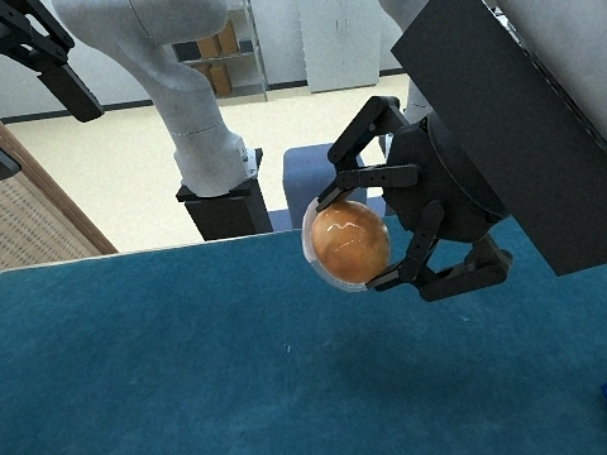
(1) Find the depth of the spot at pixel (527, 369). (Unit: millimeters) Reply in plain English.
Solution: Somewhere near 284mm.
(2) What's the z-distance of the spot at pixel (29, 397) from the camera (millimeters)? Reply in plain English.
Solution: The spot at pixel (29, 397) sits about 370mm away.
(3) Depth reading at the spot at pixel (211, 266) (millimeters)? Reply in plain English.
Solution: 487mm or so.
